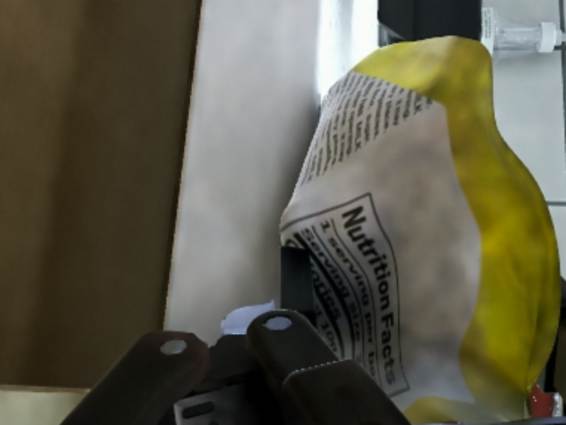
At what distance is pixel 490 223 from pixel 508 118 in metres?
0.76

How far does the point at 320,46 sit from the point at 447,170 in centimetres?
7.8

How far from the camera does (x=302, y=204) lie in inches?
6.29

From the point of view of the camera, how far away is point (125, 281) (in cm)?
43.6

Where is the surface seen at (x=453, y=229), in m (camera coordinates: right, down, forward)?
(0.032, 0.003, 0.126)

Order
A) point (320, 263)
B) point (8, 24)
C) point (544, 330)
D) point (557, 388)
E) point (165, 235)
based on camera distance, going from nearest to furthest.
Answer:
point (544, 330) < point (557, 388) < point (320, 263) < point (8, 24) < point (165, 235)

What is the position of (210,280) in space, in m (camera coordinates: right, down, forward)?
(-0.019, 0.018, 0.184)

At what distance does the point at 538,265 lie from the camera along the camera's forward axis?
0.11m

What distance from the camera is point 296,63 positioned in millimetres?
196

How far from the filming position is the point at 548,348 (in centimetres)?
10.3

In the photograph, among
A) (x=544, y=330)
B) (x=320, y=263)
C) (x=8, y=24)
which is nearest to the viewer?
(x=544, y=330)

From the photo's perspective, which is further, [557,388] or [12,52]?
[12,52]

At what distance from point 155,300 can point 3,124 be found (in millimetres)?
208

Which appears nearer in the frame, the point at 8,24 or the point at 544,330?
the point at 544,330

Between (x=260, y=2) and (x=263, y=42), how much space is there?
0.044 ft

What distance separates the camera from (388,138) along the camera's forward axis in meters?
0.15

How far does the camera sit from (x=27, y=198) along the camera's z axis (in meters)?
0.33

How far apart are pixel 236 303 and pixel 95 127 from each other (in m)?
0.24

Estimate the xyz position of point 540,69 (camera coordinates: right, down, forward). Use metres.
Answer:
(0.319, -0.178, 0.837)

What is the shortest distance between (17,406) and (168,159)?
351 millimetres

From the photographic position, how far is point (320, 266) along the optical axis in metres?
0.16

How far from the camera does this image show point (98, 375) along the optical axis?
0.40m

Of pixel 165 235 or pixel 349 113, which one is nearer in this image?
pixel 349 113
